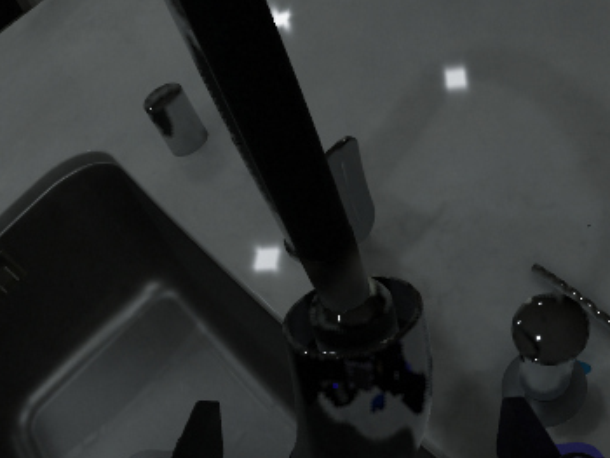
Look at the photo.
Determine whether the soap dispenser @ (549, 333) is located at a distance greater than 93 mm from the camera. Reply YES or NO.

YES

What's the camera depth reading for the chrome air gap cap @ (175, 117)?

508 mm

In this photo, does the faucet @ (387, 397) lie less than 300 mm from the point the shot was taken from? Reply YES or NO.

YES

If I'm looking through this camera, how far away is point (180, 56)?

691 mm

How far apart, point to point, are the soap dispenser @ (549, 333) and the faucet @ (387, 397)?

140 mm

